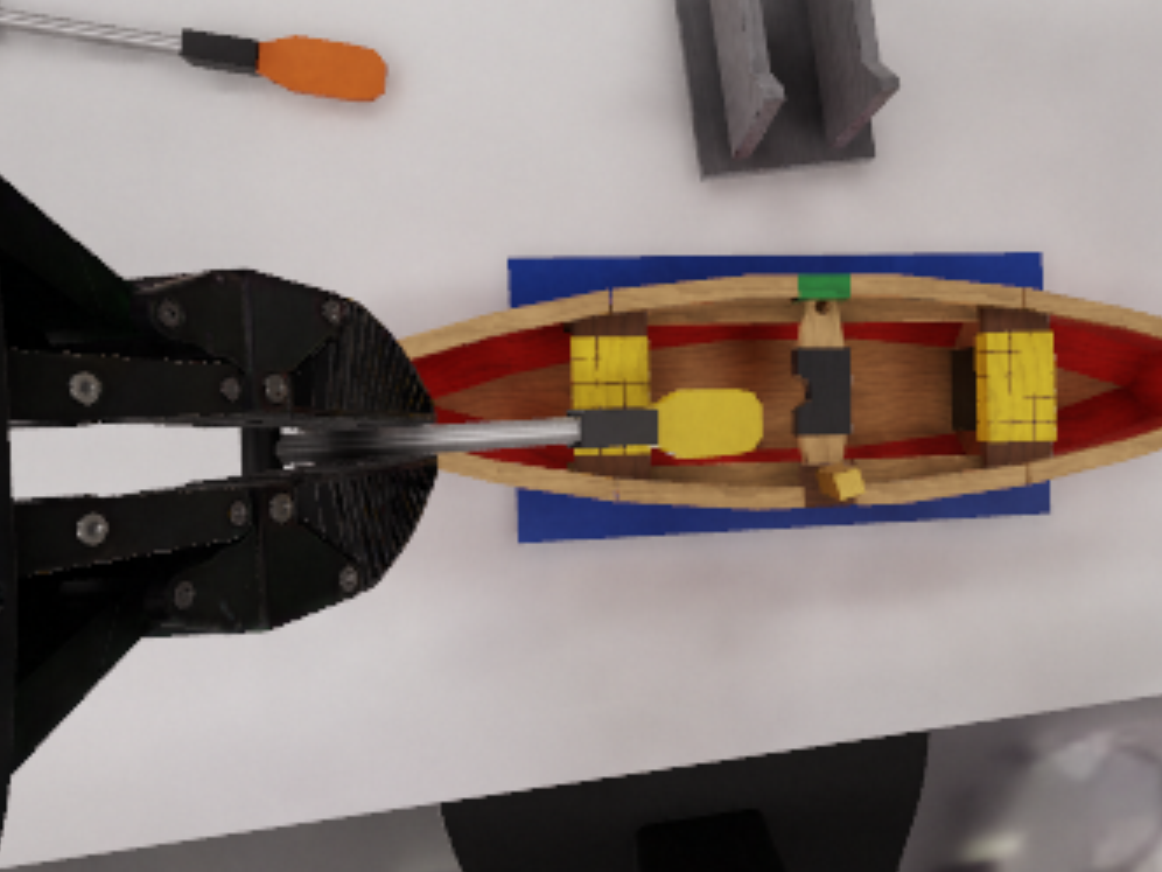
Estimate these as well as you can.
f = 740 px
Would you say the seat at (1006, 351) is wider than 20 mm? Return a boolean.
True
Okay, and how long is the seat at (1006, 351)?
65 mm
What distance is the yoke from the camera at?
302 mm
